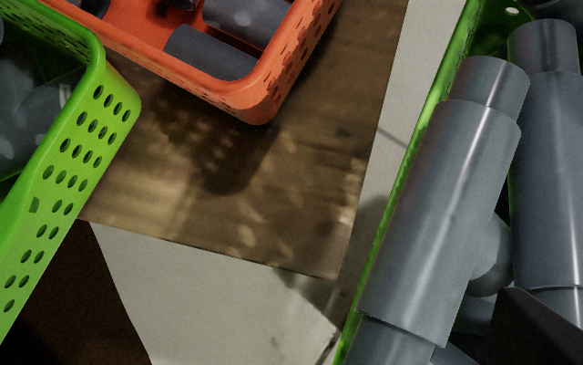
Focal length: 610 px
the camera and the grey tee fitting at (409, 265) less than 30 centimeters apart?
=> yep
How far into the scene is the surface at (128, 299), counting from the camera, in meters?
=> I'd estimate 0.570 meters.
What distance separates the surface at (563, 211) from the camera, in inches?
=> About 9.6 inches.
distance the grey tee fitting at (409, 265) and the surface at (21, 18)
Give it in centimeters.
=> The distance is about 25.2 centimeters.
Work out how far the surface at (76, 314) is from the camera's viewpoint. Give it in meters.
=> About 0.564 meters.
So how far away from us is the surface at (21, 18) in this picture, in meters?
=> Roughly 0.336 meters.
